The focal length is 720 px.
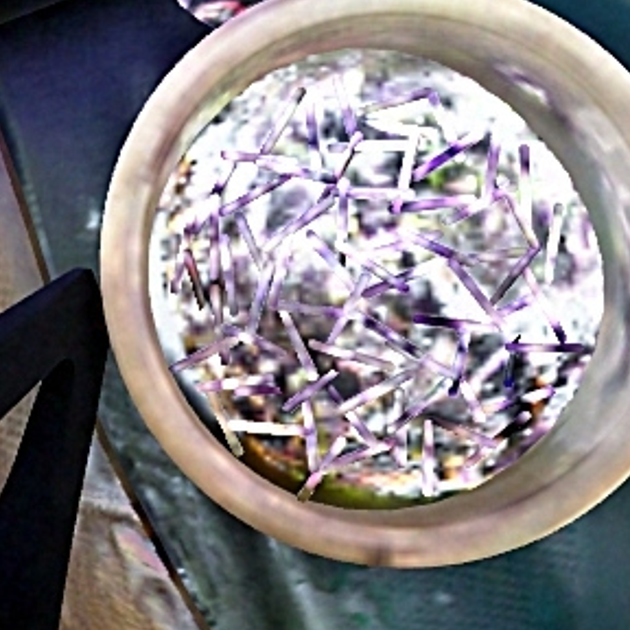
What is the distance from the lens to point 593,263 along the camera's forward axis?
0.350 feet

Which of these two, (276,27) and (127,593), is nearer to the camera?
(276,27)

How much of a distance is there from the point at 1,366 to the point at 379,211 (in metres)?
0.059

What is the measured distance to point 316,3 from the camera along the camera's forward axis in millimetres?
103

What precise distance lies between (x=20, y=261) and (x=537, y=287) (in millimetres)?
95

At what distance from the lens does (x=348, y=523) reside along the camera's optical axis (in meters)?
0.109

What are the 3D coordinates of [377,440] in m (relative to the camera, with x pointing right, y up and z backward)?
(0.009, -0.020, -0.110)

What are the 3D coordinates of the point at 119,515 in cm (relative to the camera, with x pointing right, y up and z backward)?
(-3.8, -4.0, -13.4)

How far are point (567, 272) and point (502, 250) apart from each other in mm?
11

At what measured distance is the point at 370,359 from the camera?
108 mm

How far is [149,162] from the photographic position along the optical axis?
0.358 feet

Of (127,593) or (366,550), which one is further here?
(127,593)

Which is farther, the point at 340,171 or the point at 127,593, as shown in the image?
the point at 127,593

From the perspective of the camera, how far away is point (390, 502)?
0.114m

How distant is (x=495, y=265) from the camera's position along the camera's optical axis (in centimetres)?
10.6

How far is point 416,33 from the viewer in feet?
0.361

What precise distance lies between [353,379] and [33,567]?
5.6 cm
